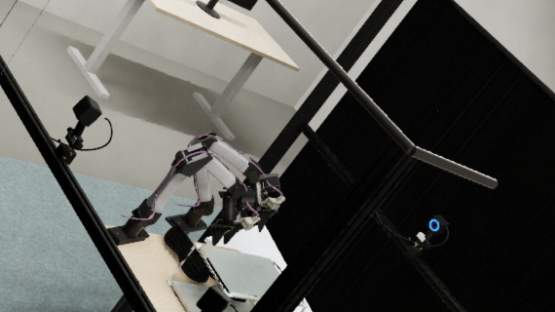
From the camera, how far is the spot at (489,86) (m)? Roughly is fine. 5.2 metres
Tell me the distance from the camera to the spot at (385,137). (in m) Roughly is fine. 5.6 metres
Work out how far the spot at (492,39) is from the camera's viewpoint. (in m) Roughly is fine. 5.2 metres
